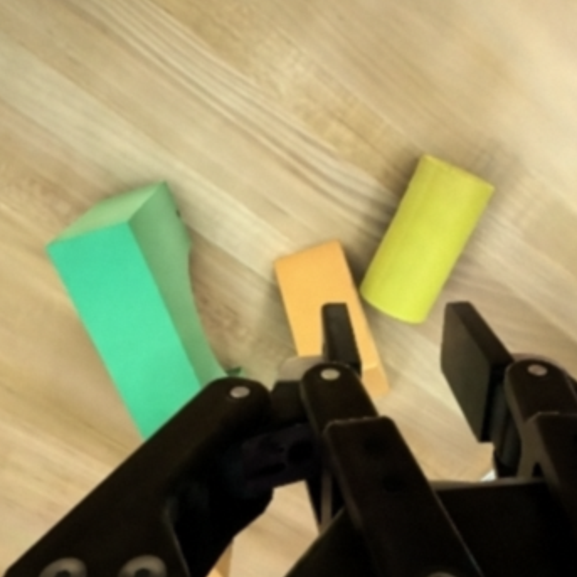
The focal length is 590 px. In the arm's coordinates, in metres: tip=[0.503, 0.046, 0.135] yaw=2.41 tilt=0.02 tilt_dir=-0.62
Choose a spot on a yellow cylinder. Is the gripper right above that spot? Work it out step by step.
Yellow cylinder: at (418, 226)
Going straight down, the gripper lands at: (349, 197)
Error right in the picture ≈ 0.030 m
Error up in the picture ≈ -0.005 m
Picture right, in the arm's axes = (cos(yaw), sin(yaw)) = (cos(2.41), sin(2.41)) = (-0.744, 0.668)
Picture up, in the arm's axes = (-sin(yaw), cos(yaw)) = (-0.668, -0.744)
Move = error right × picture right + error up × picture up = 0.030 × (-0.744, 0.668) + (-0.005) × (-0.668, -0.744) = (-0.019, 0.024) m
Goal = tip + move = (0.503, 0.046) + (-0.019, 0.024) = (0.484, 0.070) m
Distance to move = √((-0.019)² + 0.024²) = 0.031 m
Lined up (within 0.02 m)? 0.031 ≥ 0.02, so no
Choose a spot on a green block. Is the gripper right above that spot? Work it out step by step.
Green block: at (135, 263)
Going straight down, the gripper lands at: (349, 197)
Error right in the picture ≈ -0.093 m
Error up in the picture ≈ -0.008 m
Picture right, in the arm's axes = (cos(yaw), sin(yaw)) = (cos(2.41), sin(2.41)) = (-0.744, 0.668)
Picture up, in the arm's axes = (-sin(yaw), cos(yaw)) = (-0.668, -0.744)
Move = error right × picture right + error up × picture up = -0.093 × (-0.744, 0.668) + (-0.008) × (-0.668, -0.744) = (0.075, -0.056) m
Goal = tip + move = (0.503, 0.046) + (0.075, -0.056) = (0.578, -0.010) m
Distance to move = √(0.075² + (-0.056)²) = 0.094 m
Lined up (within 0.02 m)? 0.094 ≥ 0.02, so no
